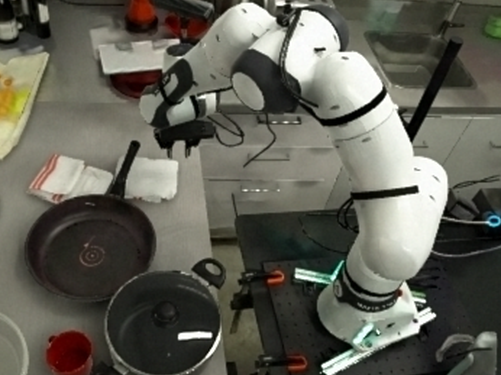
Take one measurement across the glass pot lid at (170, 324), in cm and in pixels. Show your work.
Real size ≈ 24.9 cm
Opposite edges: (104, 324), (222, 324)
Size in the image = 222 − 104 = 118 px
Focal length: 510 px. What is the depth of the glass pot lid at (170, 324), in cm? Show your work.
Depth = focal length × real size ÷ size in the image = 510 × 24.9 ÷ 118 = 107.6 cm
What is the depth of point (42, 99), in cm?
165.9
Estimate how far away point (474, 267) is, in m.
1.306
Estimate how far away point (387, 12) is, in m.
2.297
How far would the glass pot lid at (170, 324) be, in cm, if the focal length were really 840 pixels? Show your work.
Depth = focal length × real size ÷ size in the image = 840 × 24.9 ÷ 118 = 177.3 cm
